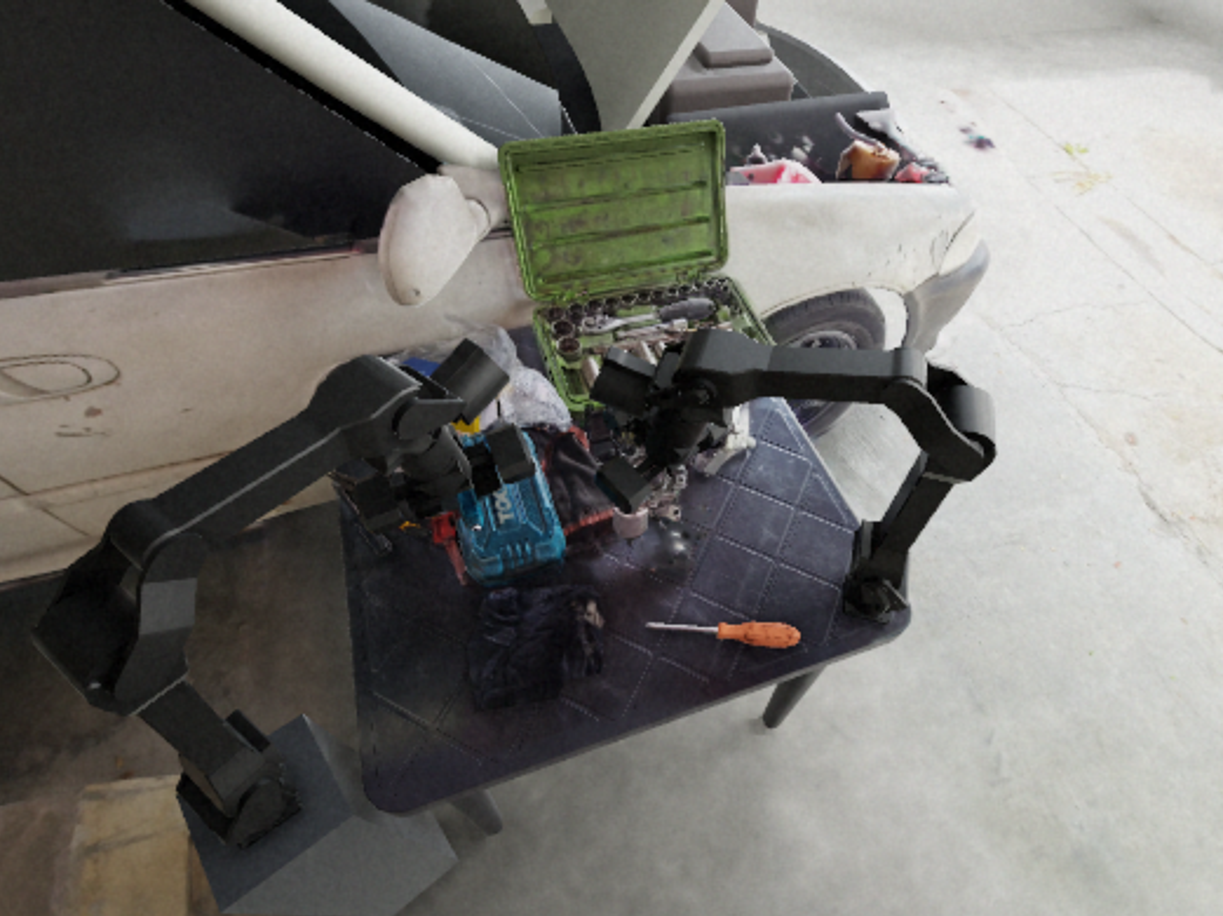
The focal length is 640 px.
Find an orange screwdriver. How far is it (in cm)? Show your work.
Position in the image: (773, 637)
Endpoints: (655, 624), (800, 636)
Span in the image = sqrt((800 - 655)^2 + (636 - 624)^2) = 145 px
Real span: about 19.3 cm
Depth = focal length * real span / span in the image = 640 * 19.3 / 145 = 85.2 cm
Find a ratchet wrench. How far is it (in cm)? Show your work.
Position in the image: (688, 306)
Endpoints: (582, 328), (715, 305)
Span in the image = sqrt((715 - 582)^2 + (328 - 305)^2) = 135 px
Real span: about 25.4 cm
Depth = focal length * real span / span in the image = 640 * 25.4 / 135 = 120.4 cm
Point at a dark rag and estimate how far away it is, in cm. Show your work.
Position in the image: (562, 621)
Endpoints: (467, 653), (600, 634)
Span in the image = sqrt((600 - 467)^2 + (653 - 634)^2) = 134 px
Real span: about 17.0 cm
Depth = focal length * real span / span in the image = 640 * 17.0 / 134 = 81.2 cm
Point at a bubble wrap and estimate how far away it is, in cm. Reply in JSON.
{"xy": [531, 405], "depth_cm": 96.8}
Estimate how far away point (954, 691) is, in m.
1.534
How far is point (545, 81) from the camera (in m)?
1.283
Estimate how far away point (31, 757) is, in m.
1.293
